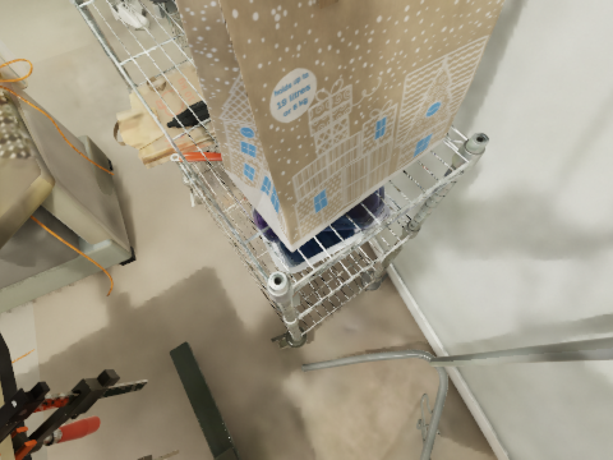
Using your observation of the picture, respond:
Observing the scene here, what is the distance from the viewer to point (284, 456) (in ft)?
3.845

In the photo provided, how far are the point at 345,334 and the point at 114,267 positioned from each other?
3.718 feet

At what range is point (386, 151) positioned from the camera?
427 millimetres

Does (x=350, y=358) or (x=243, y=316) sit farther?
(x=243, y=316)

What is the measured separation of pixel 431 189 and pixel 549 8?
29.4 cm

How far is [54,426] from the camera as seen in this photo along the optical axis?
36.7 centimetres

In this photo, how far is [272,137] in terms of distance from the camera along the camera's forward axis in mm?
285

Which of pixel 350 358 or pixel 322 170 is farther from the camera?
pixel 350 358

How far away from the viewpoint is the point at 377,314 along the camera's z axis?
1.386 meters

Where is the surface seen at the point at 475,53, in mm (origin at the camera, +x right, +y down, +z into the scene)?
(194, -205, 380)

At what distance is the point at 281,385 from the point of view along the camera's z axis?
127.0 centimetres

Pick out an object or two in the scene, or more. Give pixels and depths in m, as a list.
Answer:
- wire rack [471,146]: 0.501 m

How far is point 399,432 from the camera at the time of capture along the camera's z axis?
1.208 metres

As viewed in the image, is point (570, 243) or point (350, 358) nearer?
point (570, 243)

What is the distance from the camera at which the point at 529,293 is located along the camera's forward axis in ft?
2.397

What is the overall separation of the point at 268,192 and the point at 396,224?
2.767ft

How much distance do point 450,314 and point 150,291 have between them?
1257 millimetres

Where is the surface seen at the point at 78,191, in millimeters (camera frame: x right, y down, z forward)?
(-881, -149, 1161)
